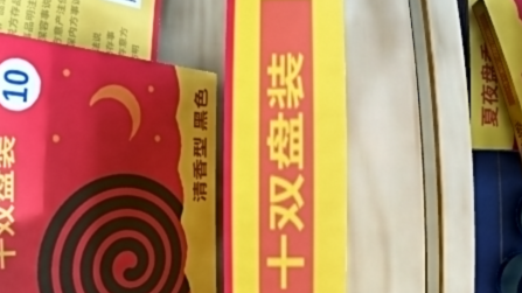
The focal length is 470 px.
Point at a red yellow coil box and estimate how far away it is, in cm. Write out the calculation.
Position in the image: (268, 56)
Opposite edges: (224, 245), (346, 245)
Apparent span = 346 - 224 = 122 px
Physical span ≈ 2.3 cm
Depth = focal length × physical span / apparent span = 470 × 2.3 / 122 = 8.9 cm
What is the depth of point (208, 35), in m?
0.23
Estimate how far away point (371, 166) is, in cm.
21.5
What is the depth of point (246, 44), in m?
0.09
